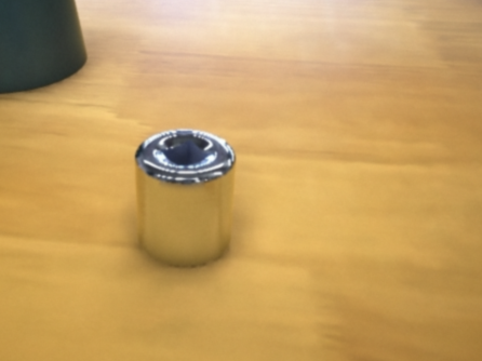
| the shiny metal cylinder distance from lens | 15 centimetres |
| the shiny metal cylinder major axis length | 4 centimetres |
